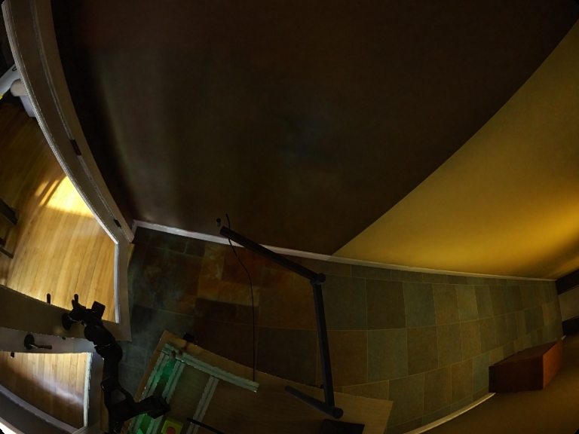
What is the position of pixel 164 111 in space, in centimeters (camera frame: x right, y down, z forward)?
(-49.6, -41.8, 83.5)

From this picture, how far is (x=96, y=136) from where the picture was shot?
90.2cm

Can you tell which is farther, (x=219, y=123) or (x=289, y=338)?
(x=289, y=338)

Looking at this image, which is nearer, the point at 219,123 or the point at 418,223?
the point at 219,123

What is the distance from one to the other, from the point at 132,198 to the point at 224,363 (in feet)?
3.869

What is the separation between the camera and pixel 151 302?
1521 mm

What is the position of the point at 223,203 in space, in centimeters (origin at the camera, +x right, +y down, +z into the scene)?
(-38.8, -7.8, 141.7)

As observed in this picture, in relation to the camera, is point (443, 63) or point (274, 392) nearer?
point (443, 63)

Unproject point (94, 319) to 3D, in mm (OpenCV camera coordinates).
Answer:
(-673, 353, 615)

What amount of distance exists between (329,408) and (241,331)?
1223mm

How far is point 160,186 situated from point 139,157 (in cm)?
25.3

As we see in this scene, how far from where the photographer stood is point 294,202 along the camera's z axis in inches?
53.95

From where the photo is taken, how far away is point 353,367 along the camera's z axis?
1730 mm

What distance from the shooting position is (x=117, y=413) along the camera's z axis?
0.386 metres

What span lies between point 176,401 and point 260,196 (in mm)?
1098

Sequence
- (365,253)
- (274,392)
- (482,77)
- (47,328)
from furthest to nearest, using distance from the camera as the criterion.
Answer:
(365,253)
(274,392)
(482,77)
(47,328)

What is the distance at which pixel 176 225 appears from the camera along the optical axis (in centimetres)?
170.7

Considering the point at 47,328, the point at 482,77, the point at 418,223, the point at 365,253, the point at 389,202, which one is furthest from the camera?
the point at 365,253

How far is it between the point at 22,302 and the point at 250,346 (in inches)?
58.84

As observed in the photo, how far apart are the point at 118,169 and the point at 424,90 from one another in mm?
1509

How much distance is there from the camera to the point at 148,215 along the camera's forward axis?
1588 mm

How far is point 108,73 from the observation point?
0.640 meters

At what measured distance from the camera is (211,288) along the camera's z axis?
1721 millimetres
